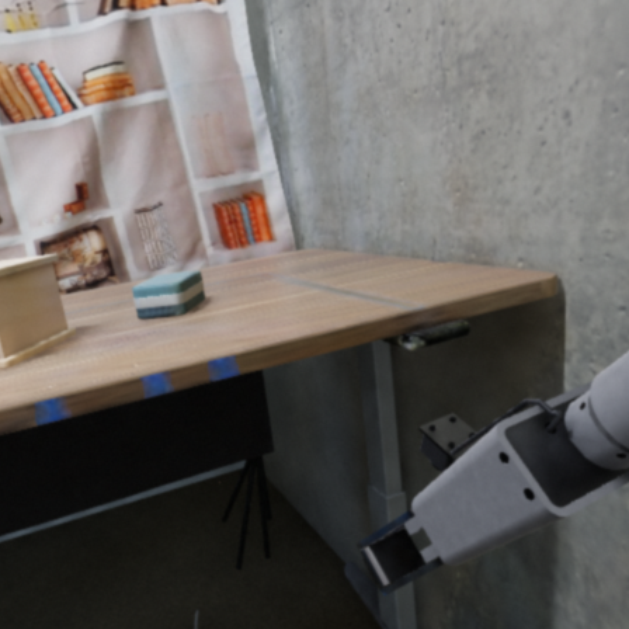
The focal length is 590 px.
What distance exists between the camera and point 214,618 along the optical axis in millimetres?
1441

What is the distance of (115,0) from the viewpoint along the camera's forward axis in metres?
1.196

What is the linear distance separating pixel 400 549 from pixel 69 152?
109.0 centimetres

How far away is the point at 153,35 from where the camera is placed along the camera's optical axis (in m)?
1.259

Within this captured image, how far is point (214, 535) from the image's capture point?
180.8 centimetres

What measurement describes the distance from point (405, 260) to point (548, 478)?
82.7 cm

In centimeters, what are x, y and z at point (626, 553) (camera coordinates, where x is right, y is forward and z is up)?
(39.2, 76.7, -30.3)

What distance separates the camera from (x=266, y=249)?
1.412 meters

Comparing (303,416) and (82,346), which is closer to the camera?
(82,346)

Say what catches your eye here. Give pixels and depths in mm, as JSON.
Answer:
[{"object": "small teal case", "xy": [155, 299], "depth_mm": 819}, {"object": "light wooden box", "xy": [11, 295], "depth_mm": 680}]

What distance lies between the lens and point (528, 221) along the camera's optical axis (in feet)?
2.699

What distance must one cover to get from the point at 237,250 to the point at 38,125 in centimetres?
48.2

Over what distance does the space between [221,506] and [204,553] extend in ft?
0.889

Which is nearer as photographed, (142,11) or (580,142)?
(580,142)

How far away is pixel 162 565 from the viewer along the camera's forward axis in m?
1.680

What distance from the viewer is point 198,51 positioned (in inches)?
52.15

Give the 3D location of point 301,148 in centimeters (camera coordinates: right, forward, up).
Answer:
(-3.4, 139.1, 37.6)

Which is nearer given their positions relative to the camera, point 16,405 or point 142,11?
point 16,405
